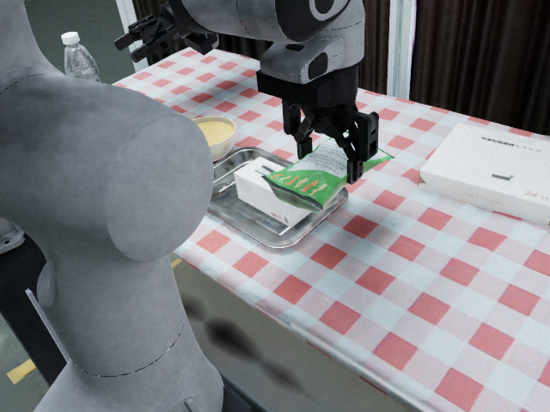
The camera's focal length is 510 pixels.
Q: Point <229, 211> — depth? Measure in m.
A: 0.841 metres
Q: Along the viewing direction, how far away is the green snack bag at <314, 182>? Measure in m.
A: 0.659 metres
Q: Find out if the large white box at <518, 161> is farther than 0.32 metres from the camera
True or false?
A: True
